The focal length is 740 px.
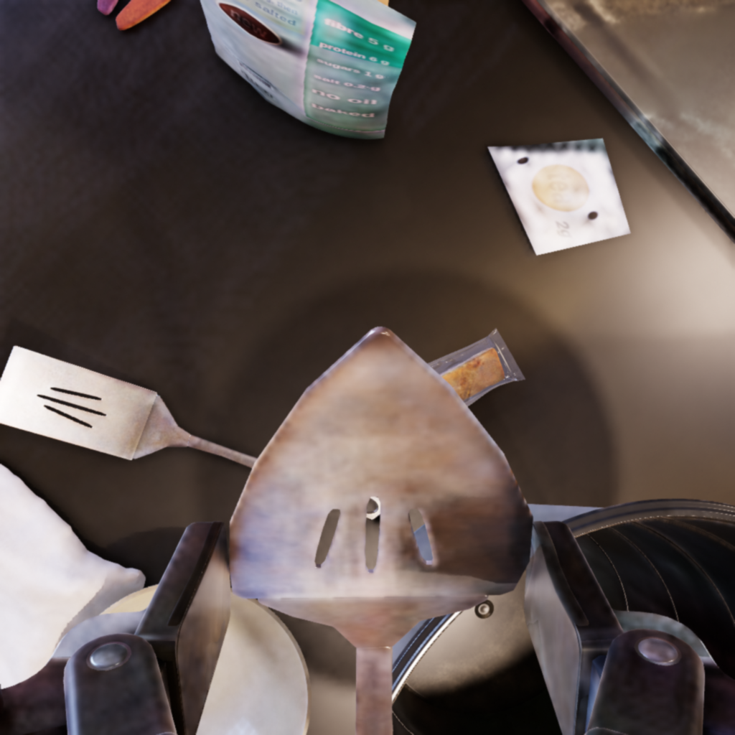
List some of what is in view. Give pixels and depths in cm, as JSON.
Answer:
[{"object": "small white packet", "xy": [552, 177], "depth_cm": 57.2}]

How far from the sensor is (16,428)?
52.9 centimetres

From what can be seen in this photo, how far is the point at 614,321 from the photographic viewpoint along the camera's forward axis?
0.58 m

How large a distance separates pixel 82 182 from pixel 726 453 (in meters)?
0.54

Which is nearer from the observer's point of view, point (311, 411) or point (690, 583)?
point (311, 411)

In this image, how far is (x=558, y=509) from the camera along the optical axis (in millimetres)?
389

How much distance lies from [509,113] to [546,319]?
160mm

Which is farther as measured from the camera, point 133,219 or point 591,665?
point 133,219

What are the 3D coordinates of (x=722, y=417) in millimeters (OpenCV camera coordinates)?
(285, 40, 598)

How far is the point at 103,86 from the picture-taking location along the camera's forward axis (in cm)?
53.2

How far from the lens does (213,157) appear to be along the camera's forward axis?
21.36 inches

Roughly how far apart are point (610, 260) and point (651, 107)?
117 mm

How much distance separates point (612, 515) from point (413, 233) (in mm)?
313

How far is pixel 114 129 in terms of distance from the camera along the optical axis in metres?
0.53

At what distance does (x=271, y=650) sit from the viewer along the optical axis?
20.75 inches

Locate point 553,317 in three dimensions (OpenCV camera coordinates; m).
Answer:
(0.145, -0.039, 0.578)

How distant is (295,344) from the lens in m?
0.55

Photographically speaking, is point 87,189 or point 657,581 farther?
point 87,189
